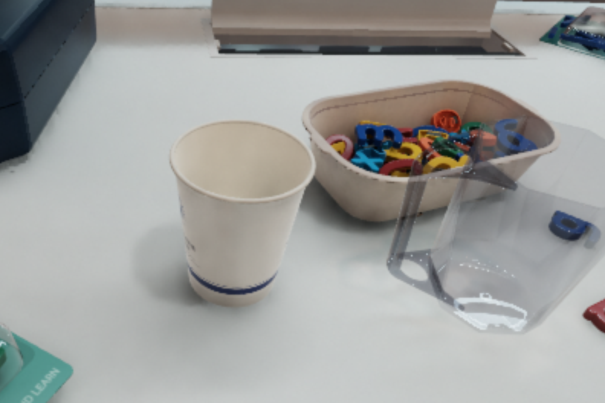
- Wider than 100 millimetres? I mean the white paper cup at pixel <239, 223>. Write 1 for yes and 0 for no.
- 0
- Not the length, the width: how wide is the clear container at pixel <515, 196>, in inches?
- 3.9 inches
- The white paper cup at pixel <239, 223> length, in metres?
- 0.103 metres
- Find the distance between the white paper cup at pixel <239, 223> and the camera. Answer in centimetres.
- 25.6 centimetres
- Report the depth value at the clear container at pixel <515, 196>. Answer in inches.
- 9.6 inches
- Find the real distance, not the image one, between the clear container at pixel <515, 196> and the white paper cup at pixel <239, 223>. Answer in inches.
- 5.0 inches
